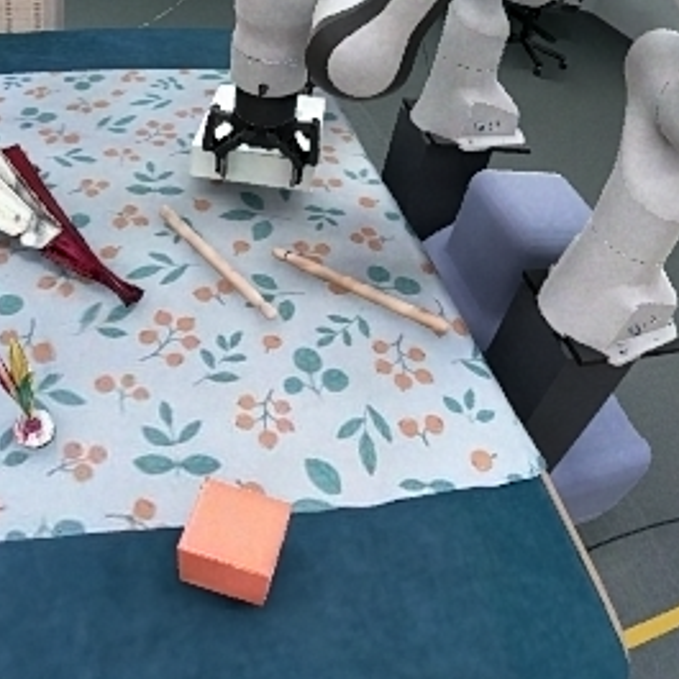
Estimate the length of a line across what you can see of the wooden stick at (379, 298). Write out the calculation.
Actual size ≈ 23.5 cm
Edges: (272, 249), (447, 329)
Size in the image = √((447 - 272)² + (329 - 249)²) = 192 px
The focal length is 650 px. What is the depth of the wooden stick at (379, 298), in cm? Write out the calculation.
Depth = focal length × actual size / size in the image = 650 × 23.5 / 192 = 79.6 cm
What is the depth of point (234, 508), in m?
0.49
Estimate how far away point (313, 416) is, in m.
0.65
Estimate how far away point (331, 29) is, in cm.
53.7
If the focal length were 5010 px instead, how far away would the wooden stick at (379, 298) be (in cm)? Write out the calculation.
Depth = focal length × actual size / size in the image = 5010 × 23.5 / 192 = 613.2 cm
